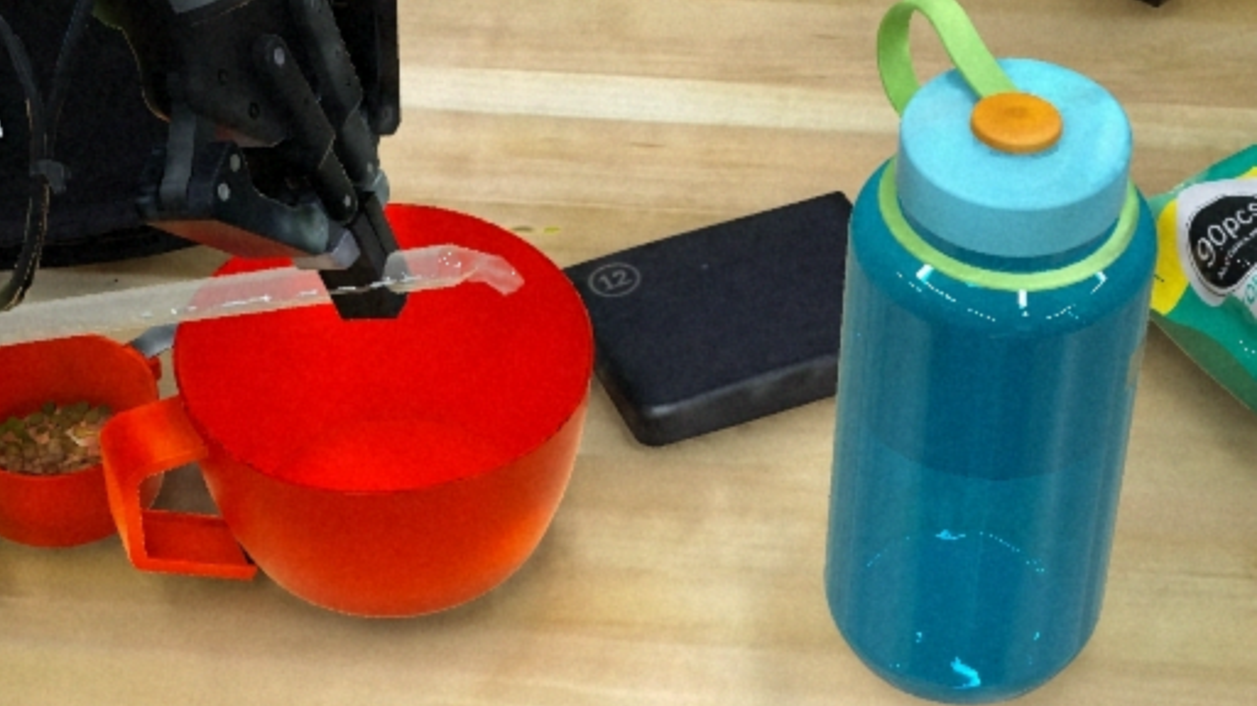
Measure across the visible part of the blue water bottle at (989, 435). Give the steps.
True size ≈ 8.9 cm
Edge pixels: (836, 421), (1126, 449)
Apparent size = sqrt((1126 - 836)^2 + (449 - 421)^2) = 291 px
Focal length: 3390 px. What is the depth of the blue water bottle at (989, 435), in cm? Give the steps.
Depth = focal length * true size / apparent size = 3390 * 8.9 / 291 = 103.7 cm
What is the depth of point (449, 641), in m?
1.130
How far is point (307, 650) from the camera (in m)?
1.129
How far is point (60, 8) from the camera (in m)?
1.324
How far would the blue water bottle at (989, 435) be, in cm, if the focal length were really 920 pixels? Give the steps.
Depth = focal length * true size / apparent size = 920 * 8.9 / 291 = 28.1 cm
